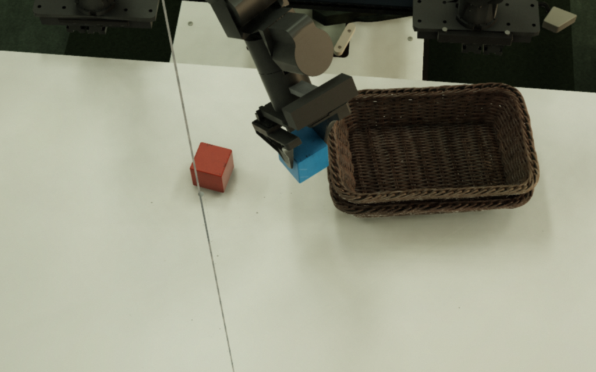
(1) For this image, is the red cube at (211, 159) less than 2 feet away from the camera? Yes or no?
Solution: No.
(2) distance camera the dark brown wicker basket at (340, 175)
Give it in feet. Round it.
Solution: Around 5 feet.
(3) depth from camera for the surface at (136, 251)
Give it in feet. Round it.
Solution: Close to 5 feet.
(4) the depth at the surface at (380, 276) in feet? Round it.
Solution: I'd say 5 feet.
(5) From where this photo was taken, how far away is the surface at (97, 190) in feet? Round it.
Solution: The depth is 5 feet.
(6) Quick sanity check: the surface at (147, 209) more than 8 feet out from the camera? Yes or no?
Solution: No.
(7) Please tell me the depth of the surface at (440, 122) as seen from the camera. Give it in feet. Round it.
Solution: 5 feet.
(8) In this image, is the surface at (128, 222) over 3 feet away from the camera? Yes or no?
Solution: Yes.
